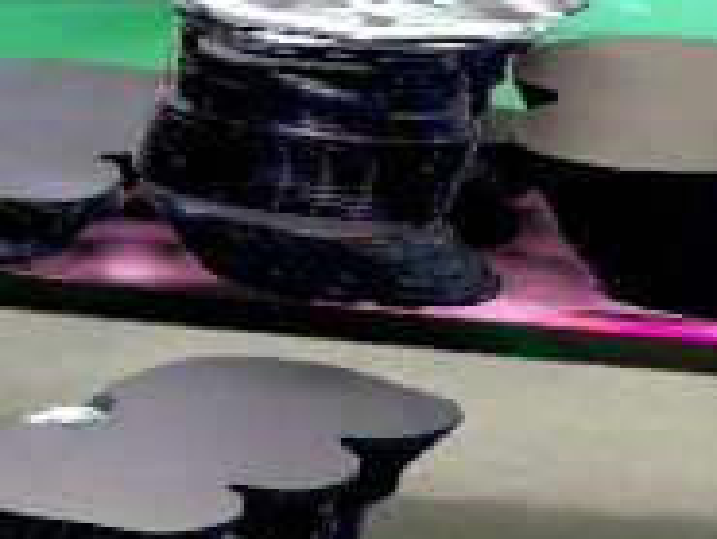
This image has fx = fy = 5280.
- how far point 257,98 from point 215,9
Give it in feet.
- about 0.3 feet
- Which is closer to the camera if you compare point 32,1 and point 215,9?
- point 215,9
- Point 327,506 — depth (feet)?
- about 12.9 feet
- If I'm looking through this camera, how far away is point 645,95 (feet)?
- about 14.3 feet
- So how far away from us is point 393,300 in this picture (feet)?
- about 13.8 feet
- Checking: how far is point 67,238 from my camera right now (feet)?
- about 14.1 feet
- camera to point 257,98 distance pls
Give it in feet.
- about 13.9 feet
